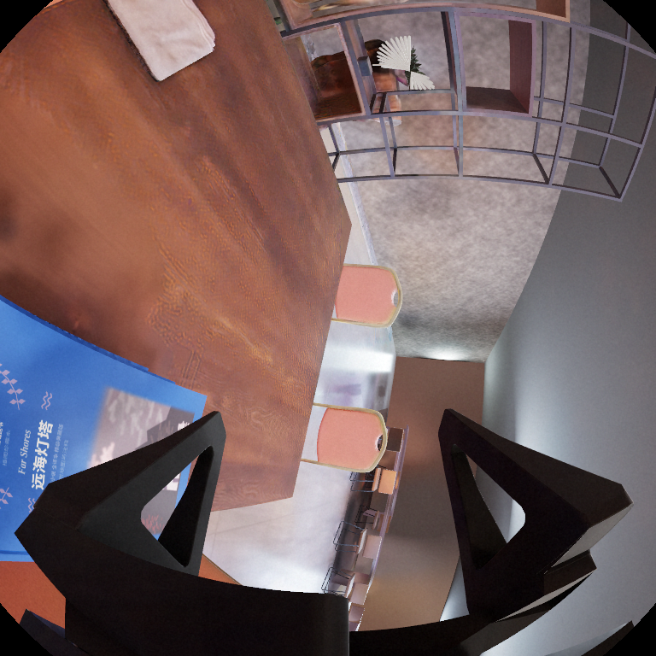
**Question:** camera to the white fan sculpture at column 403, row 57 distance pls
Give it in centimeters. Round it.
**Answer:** 91

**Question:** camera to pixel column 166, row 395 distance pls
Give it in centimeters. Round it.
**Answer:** 20

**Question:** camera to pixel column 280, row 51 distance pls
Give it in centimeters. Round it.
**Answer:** 51

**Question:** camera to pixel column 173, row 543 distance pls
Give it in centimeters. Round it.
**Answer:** 7

